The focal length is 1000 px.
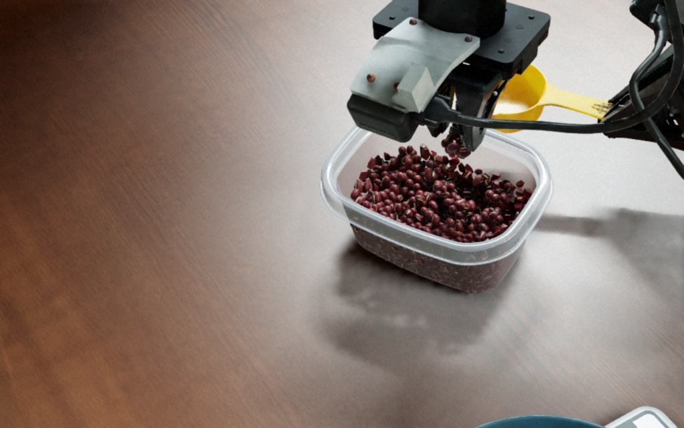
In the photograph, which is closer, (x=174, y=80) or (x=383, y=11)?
(x=383, y=11)

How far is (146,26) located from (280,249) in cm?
34.0

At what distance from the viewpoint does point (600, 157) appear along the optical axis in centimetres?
81.7

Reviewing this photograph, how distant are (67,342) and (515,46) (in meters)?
0.399

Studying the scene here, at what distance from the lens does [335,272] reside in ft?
2.540

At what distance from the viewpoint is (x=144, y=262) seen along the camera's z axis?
0.806 m

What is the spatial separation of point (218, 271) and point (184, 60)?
0.881 ft

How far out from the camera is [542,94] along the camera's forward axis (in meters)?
0.766

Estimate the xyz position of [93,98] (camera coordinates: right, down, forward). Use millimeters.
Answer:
(-234, -109, 949)

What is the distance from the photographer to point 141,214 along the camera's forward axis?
84.2 centimetres

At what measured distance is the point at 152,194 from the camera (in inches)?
33.68

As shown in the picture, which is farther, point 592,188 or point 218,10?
point 218,10

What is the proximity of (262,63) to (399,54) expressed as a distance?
0.347 m

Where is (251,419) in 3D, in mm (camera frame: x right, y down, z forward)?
(-63, 143, 699)

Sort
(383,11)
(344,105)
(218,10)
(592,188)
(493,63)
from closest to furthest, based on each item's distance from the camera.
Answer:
1. (493,63)
2. (383,11)
3. (592,188)
4. (344,105)
5. (218,10)

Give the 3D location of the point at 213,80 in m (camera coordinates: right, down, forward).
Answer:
(-0.121, -0.125, 0.943)

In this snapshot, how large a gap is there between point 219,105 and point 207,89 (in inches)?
1.04

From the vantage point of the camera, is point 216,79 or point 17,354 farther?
point 216,79

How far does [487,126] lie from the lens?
600 millimetres

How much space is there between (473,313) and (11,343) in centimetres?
35.3

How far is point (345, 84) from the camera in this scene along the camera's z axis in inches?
36.04

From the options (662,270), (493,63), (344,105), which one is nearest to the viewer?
(493,63)

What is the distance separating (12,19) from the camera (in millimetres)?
1051
